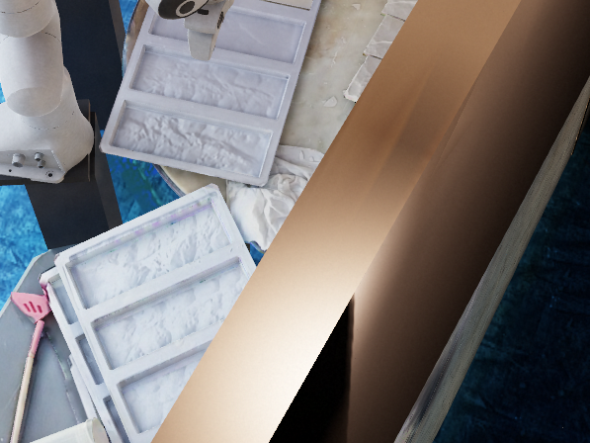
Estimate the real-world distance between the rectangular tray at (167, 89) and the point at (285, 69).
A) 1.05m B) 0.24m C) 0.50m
B
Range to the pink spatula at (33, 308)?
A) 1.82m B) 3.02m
B
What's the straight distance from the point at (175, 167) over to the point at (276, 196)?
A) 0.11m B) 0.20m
B
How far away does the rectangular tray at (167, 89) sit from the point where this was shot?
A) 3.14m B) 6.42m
A
